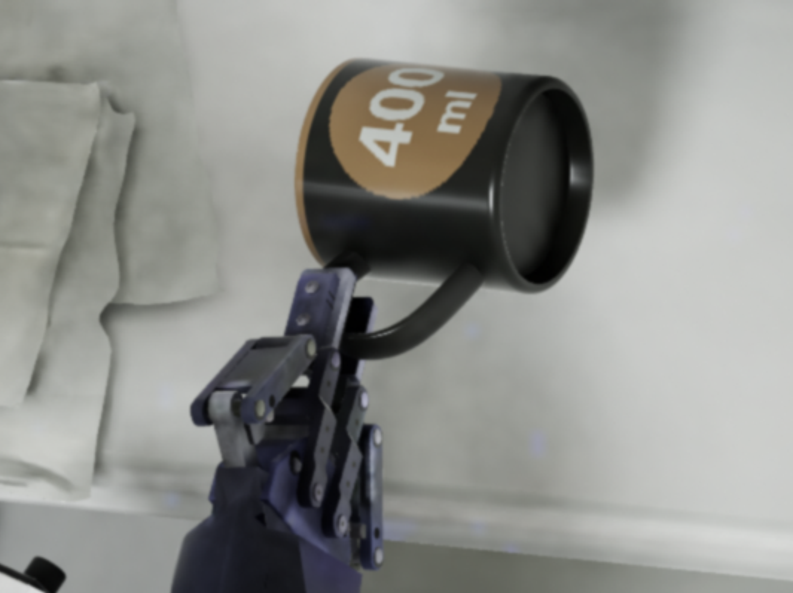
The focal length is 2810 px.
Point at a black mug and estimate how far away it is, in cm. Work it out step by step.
Position in the image: (463, 210)
Endpoints: (296, 209), (590, 209)
Size in pixels = 590 - 296 = 294 px
Actual size ≈ 12.2 cm
Depth = focal length * actual size / size in pixels = 2810 * 12.2 / 294 = 116.6 cm
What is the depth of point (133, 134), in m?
1.264
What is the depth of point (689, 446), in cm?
118.5
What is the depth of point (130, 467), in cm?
118.7
